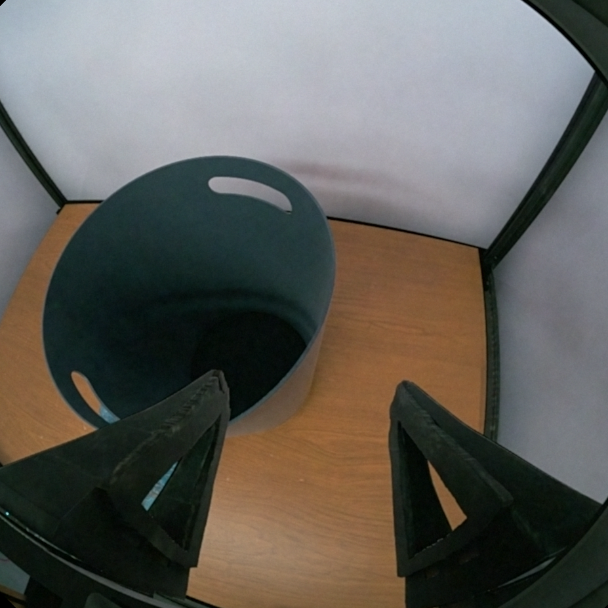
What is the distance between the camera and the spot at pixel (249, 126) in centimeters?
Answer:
42.0
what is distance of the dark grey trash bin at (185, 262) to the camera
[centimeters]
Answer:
32.8
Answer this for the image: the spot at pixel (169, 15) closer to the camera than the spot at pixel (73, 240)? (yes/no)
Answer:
no
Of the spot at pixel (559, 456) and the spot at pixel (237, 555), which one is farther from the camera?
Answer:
spot at pixel (237, 555)
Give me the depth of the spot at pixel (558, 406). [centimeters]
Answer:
27.9
